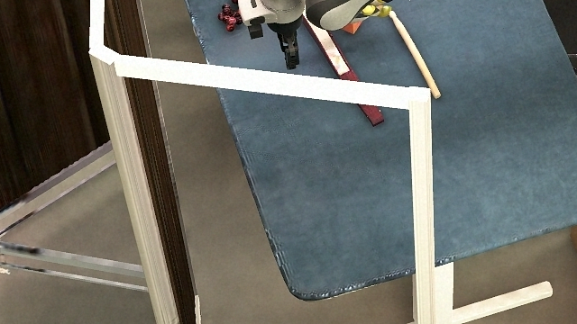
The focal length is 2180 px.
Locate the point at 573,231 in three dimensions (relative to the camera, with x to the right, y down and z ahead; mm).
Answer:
(665, 163, 5075)

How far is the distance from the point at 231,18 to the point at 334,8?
0.483 m

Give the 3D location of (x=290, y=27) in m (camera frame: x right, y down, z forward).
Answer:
(0.005, -0.270, 4.354)

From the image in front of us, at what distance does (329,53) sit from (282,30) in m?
0.229

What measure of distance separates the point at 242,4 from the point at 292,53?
145mm

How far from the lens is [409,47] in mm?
4572

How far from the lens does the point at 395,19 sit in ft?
15.129

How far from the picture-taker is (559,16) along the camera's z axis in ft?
17.360

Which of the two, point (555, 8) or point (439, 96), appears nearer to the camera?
point (439, 96)

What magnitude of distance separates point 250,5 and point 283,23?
0.077 metres

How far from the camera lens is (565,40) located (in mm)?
5254

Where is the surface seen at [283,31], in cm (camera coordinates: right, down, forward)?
(-1.0, -26.1, 436.3)

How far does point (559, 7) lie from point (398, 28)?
830 mm

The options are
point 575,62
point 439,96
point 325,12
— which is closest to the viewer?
point 325,12

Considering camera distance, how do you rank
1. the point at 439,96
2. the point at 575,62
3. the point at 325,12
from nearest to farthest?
the point at 325,12 → the point at 439,96 → the point at 575,62

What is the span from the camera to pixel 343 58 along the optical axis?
14.949ft

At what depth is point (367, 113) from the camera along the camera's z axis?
4.491 m

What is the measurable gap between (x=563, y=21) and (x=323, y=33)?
3.022 ft

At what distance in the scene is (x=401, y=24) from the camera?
15.099 feet

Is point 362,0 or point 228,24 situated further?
point 228,24

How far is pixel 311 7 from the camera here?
4190 millimetres

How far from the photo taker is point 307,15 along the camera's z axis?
421.1cm

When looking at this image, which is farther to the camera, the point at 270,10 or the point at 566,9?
the point at 566,9
